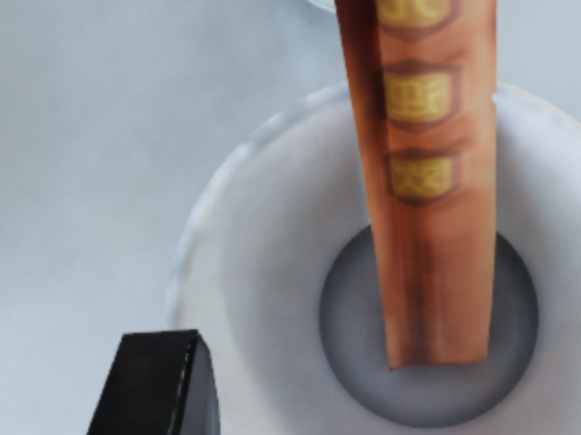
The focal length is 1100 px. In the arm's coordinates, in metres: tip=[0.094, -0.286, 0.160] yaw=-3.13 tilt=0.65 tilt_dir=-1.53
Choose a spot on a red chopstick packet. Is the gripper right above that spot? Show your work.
Red chopstick packet: pixel (401, 58)
Where the gripper would land: (452, 340)
Error right in the picture ≈ -0.009 m
Error up in the picture ≈ 0.049 m
Picture right, in the arm's axes = (cos(yaw), sin(yaw)) = (cos(-3.13), sin(-3.13)) = (-1.000, -0.012)
Picture up, in the arm's axes = (-sin(yaw), cos(yaw)) = (0.012, -1.000)
Move = error right × picture right + error up × picture up = -0.009 × (-1.000, -0.012) + 0.049 × (0.012, -1.000) = (0.010, -0.049) m
Goal = tip + move = (0.094, -0.286) + (0.010, -0.049) = (0.104, -0.335) m
Distance to move = √(0.010² + (-0.049)²) = 0.050 m
Lined up (within 0.02 m)? 0.050 ≥ 0.02, so no
